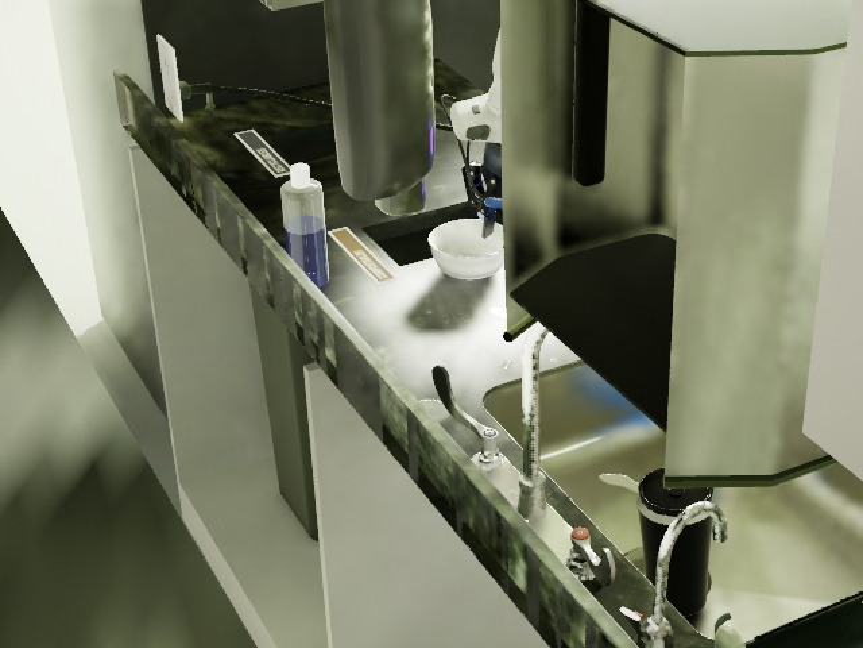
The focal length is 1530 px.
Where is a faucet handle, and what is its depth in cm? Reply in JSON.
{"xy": [441, 389], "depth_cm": 178.5}
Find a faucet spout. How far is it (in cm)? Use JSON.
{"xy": [530, 442], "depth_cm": 162.2}
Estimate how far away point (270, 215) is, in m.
2.36
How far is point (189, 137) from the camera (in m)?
2.62
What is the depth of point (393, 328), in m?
2.06
